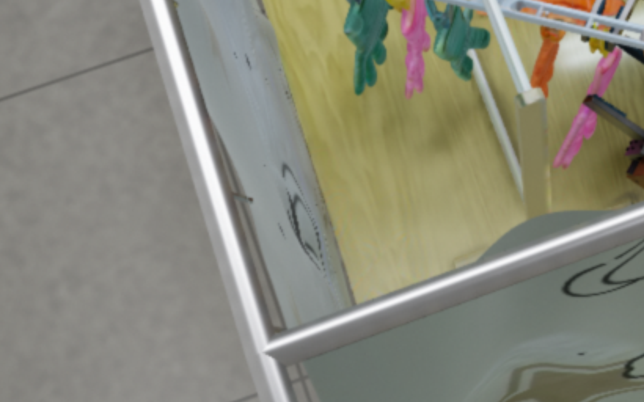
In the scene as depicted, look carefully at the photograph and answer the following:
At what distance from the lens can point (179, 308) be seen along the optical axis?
2942 millimetres

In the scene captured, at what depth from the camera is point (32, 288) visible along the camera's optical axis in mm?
2971

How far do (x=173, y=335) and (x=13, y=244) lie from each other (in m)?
0.30

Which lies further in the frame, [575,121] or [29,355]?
[29,355]

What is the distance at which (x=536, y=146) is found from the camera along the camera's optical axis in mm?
1836

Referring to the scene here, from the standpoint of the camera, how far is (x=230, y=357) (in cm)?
291.1

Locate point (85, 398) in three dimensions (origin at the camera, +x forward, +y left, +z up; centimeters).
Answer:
(290.9, 35.8, -29.9)

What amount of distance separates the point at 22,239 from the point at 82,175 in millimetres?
137

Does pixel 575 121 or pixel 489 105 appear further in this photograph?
pixel 489 105

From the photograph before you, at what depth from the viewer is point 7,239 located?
3.00 metres

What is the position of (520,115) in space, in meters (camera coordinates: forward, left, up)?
(1.744, -0.184, 0.079)

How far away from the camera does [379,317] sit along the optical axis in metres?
1.07

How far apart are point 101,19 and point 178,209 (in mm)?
356

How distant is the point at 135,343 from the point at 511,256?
6.237ft

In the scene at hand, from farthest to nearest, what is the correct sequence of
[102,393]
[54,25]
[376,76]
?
[54,25], [102,393], [376,76]

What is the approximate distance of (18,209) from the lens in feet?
9.89

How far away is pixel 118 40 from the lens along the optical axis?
10.143 feet
